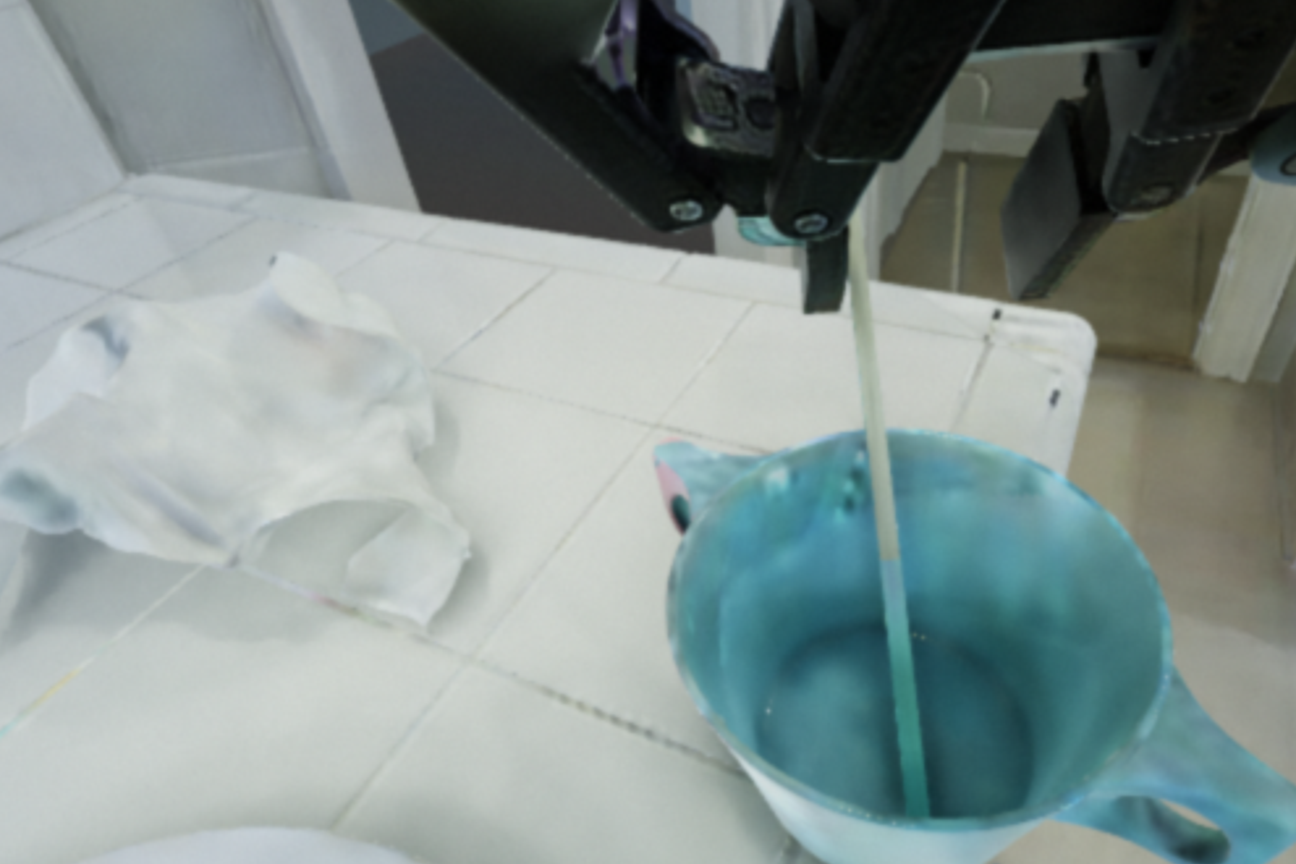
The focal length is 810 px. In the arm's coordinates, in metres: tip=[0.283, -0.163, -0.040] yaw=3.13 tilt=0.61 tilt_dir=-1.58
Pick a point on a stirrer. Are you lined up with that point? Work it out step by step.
Stirrer: at (873, 396)
Where the gripper would land if lowered vertically: (905, 456)
Offset right in the picture ≈ -0.008 m
Offset up in the picture ≈ 0.006 m
Picture right, in the arm's axes = (cos(yaw), sin(yaw)) = (cos(3.13), sin(3.13)) = (-1.000, 0.012)
Picture up, in the arm's axes = (-sin(yaw), cos(yaw)) = (-0.012, -1.000)
Move = offset right · picture right + offset up · picture up = -0.008 · (-1.000, 0.012) + 0.006 · (-0.012, -1.000) = (0.008, -0.006) m
New position = tip + move = (0.283, -0.163) + (0.008, -0.006) = (0.291, -0.169) m
Distance to move = √(0.008² + (-0.006)²) = 0.010 m
Lined up (within 0.02 m)? 0.010 < 0.02, so yes
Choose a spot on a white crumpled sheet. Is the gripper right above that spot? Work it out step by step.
White crumpled sheet: at (210, 477)
Where the gripper would land if lowered vertically: (905, 456)
Offset right in the picture ≈ -0.211 m
Offset up in the picture ≈ 0.036 m, after correcting for the viewing angle (in raw pixels, the point is below the landing spot)
Picture right, in the arm's axes = (cos(yaw), sin(yaw)) = (cos(3.13), sin(3.13)) = (-1.000, 0.012)
Picture up, in the arm's axes = (-sin(yaw), cos(yaw)) = (-0.012, -1.000)
Move = offset right · picture right + offset up · picture up = -0.211 · (-1.000, 0.012) + 0.036 · (-0.012, -1.000) = (0.211, -0.039) m
New position = tip + move = (0.283, -0.163) + (0.211, -0.039) = (0.494, -0.202) m
Distance to move = √(0.211² + (-0.039)²) = 0.215 m
Lined up (within 0.02 m)? 0.215 ≥ 0.02, so no
